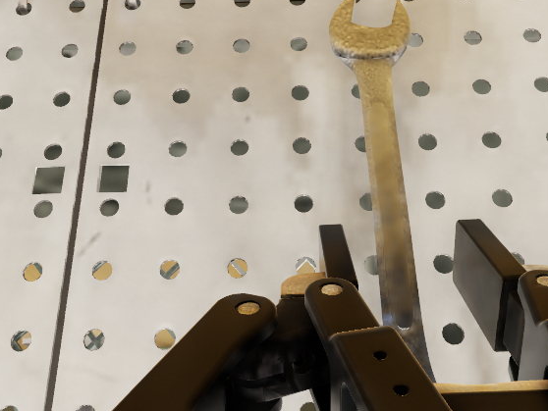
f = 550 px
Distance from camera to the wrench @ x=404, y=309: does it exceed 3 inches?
Yes.
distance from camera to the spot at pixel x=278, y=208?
About 21.1 centimetres.
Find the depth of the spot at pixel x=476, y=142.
About 21.8 centimetres.
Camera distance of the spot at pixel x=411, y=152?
About 21.7 centimetres.
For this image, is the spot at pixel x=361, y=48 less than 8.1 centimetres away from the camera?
No.
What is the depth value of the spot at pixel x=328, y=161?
About 21.8 centimetres.
